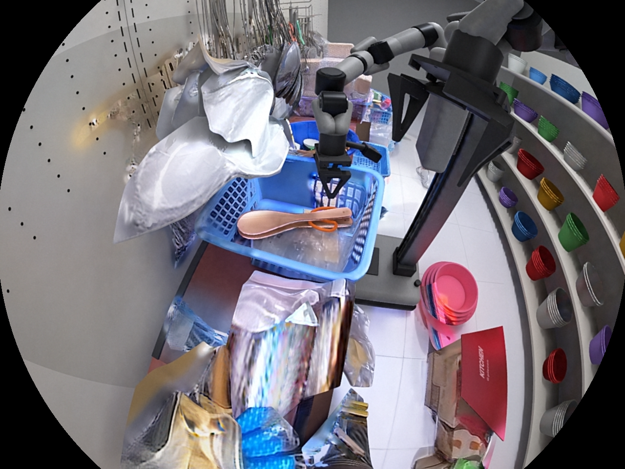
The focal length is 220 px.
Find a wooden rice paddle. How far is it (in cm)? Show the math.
Pixel: (262, 219)
Opposite edges: (237, 223), (352, 214)
Size in pixels = √((352 - 237)² + (223 - 214)²) = 115 px
True size ≈ 31.9 cm
Depth = focal length × true size / size in pixels = 220 × 31.9 / 115 = 61.0 cm
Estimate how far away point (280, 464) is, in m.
0.236
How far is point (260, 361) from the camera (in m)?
0.317
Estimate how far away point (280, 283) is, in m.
0.399
